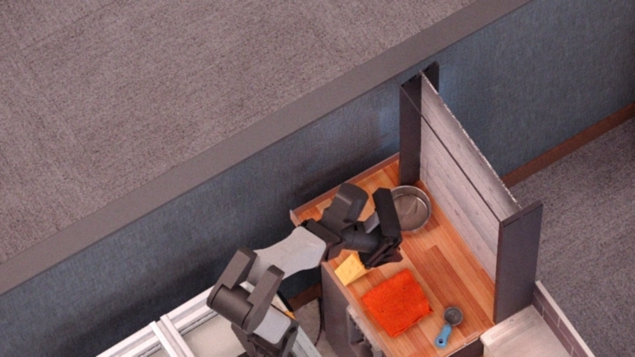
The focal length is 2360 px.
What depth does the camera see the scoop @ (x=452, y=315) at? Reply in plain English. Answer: In camera coordinates, the scoop @ (x=452, y=315) has a depth of 14.8 feet.
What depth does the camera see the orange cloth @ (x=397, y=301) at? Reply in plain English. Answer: In camera coordinates, the orange cloth @ (x=397, y=301) has a depth of 14.8 feet.
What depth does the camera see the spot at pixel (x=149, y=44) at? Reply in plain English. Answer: In camera coordinates, the spot at pixel (x=149, y=44) has a depth of 17.9 feet.
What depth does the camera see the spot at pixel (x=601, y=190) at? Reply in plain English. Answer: In camera coordinates, the spot at pixel (x=601, y=190) has a depth of 17.2 feet.
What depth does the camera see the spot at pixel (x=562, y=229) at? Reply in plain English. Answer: In camera coordinates, the spot at pixel (x=562, y=229) has a depth of 17.1 feet.
